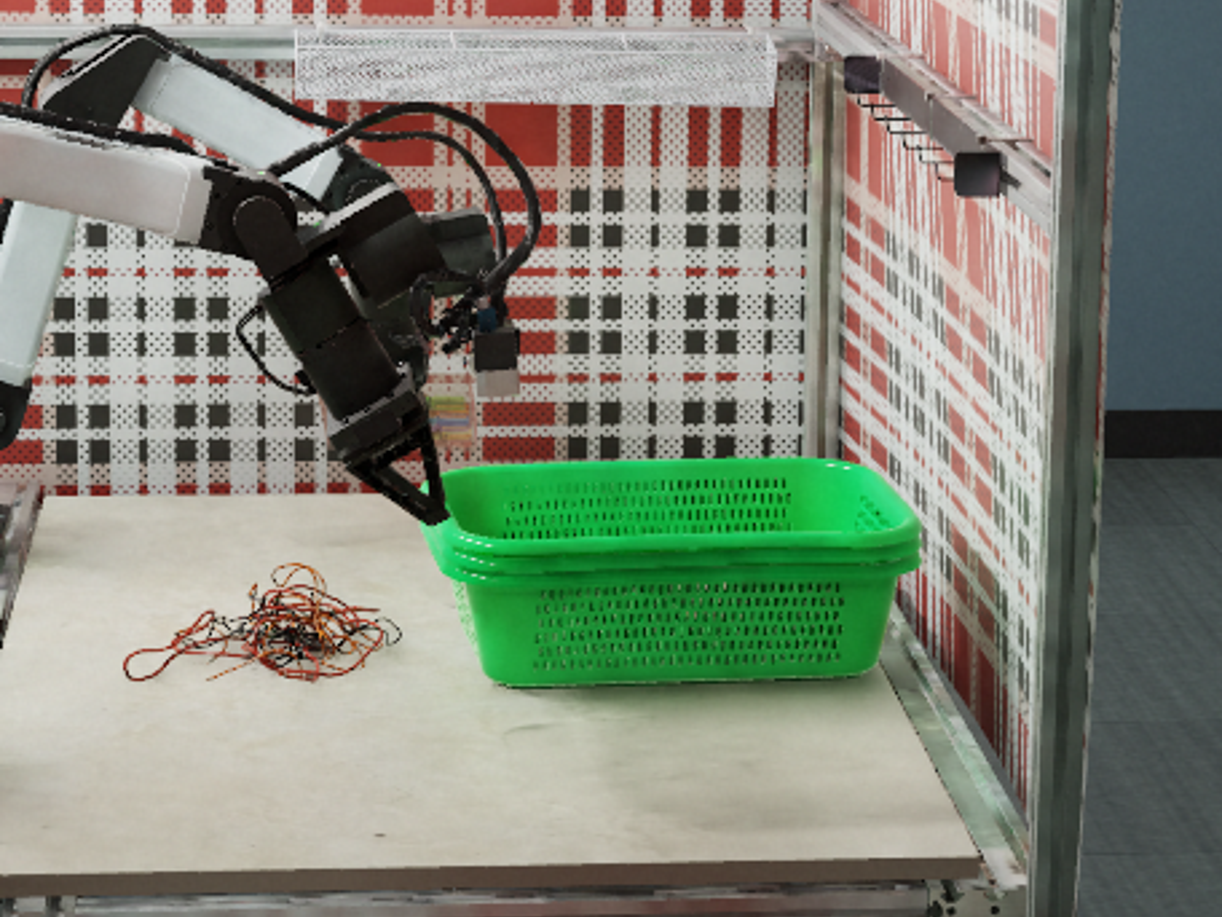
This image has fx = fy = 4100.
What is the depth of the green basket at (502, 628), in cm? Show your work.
Real size ≈ 33.5 cm
Edge pixels: (456, 605), (886, 631)
Size in pixels = √((886 − 456)² + (631 − 605)²) = 431 px
Distance from the camera = focal length × real size ÷ size in pixels = 4100 × 33.5 ÷ 431 = 318.7 cm
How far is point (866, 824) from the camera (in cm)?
285.0
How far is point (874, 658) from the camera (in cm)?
321.8
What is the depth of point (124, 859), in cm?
273.8
